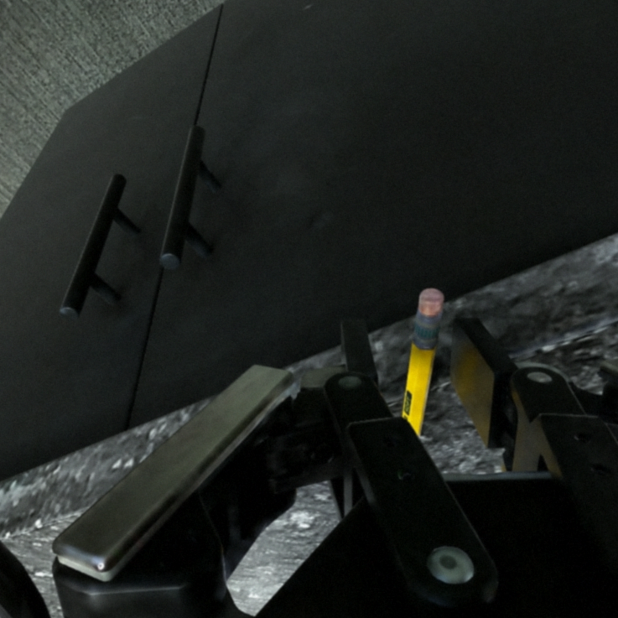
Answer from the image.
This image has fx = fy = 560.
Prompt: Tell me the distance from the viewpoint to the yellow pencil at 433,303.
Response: The depth is 15.6 centimetres.

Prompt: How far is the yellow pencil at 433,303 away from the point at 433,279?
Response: Looks like 9.2 centimetres.

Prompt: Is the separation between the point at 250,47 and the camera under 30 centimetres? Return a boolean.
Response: false

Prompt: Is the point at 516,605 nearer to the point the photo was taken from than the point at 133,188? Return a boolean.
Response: true

